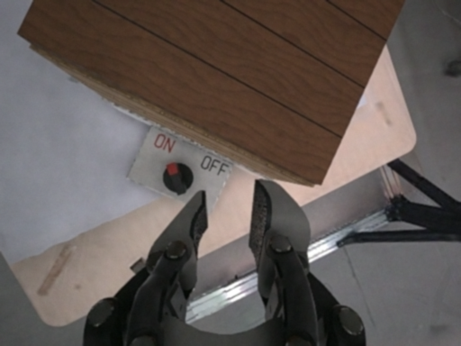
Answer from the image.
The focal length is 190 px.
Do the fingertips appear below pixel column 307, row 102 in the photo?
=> Yes
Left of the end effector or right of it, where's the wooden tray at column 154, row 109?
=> Left
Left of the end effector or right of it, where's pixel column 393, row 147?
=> Right
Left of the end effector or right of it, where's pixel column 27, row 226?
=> Left
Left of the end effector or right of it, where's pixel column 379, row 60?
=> Right
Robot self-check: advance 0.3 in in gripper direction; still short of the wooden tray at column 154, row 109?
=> Yes
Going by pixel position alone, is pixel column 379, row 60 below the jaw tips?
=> No
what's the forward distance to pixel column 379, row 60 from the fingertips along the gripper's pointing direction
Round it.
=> 10 in
